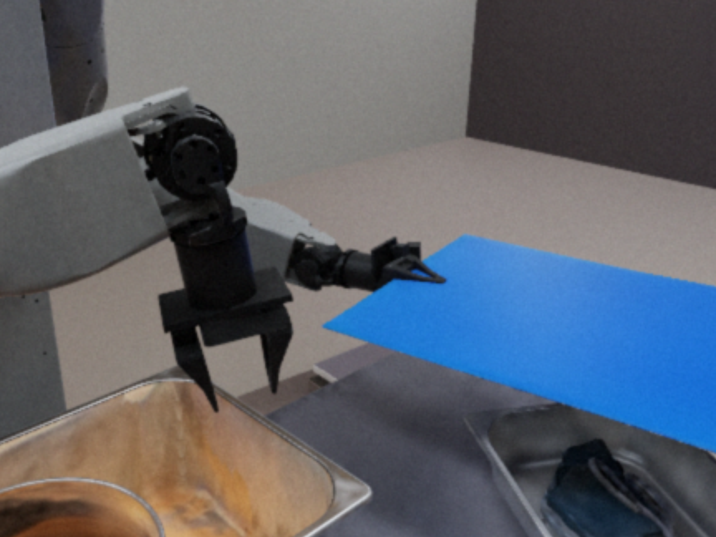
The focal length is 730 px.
### Point (145, 217) to the blue board at (589, 347), how far, in inches? Use a full sentence.
The straight-line distance between point (145, 217) and the blue board at (589, 347) is 22.6 in.

### Kindly provide the distance between point (105, 184) and point (688, 305). Measure in inches. Use a full sentence.
Point (105, 184) and point (688, 305) are 31.5 in apart.

### Is the camera more than 30 in away from point (145, 217)?
no

### Guess how far the blue board at (589, 347) is from the lens. Measure in inches. Use a full sentence.
Looking through the camera, the blue board at (589, 347) is about 34.3 in away.

### What distance is point (688, 305) from the camera at, in inches? Use a full sentence.
As far as I can tell, point (688, 305) is 38.9 in from the camera.

